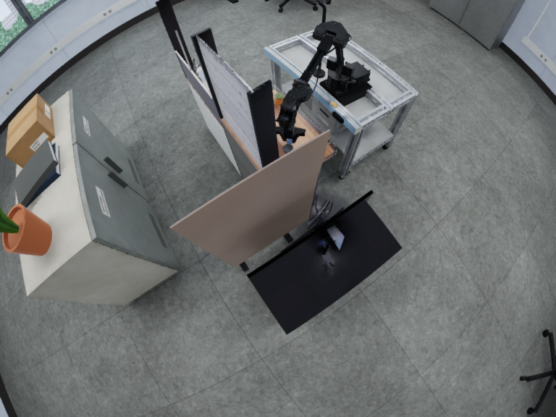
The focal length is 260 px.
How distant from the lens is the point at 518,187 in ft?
4.410

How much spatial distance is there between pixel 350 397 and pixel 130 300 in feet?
4.098

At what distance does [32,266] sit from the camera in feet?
1.944

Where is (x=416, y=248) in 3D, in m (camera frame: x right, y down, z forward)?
(0.758, 0.220, 1.261)

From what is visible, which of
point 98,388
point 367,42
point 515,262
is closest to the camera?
point 98,388

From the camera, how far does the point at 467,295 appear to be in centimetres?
114.2

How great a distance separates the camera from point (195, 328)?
3.860 ft

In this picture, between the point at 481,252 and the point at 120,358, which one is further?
the point at 481,252

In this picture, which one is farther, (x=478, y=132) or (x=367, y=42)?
(x=367, y=42)

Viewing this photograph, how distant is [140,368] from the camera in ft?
3.593

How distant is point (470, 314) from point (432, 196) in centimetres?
74.8

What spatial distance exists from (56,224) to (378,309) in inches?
56.60

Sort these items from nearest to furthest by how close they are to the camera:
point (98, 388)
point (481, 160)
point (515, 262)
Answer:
1. point (98, 388)
2. point (515, 262)
3. point (481, 160)

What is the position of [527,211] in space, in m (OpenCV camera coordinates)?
(1.853, 0.019, 1.279)

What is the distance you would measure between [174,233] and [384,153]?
4.356ft

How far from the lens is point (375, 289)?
1205mm

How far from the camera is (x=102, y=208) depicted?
2.468 ft

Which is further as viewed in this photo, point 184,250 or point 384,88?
point 184,250

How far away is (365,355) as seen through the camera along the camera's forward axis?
1090 mm

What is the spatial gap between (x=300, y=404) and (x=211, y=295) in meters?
0.725

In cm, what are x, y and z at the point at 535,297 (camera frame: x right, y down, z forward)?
(178.0, 61.3, 106.7)

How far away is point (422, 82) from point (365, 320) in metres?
1.815

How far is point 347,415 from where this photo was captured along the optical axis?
0.979m
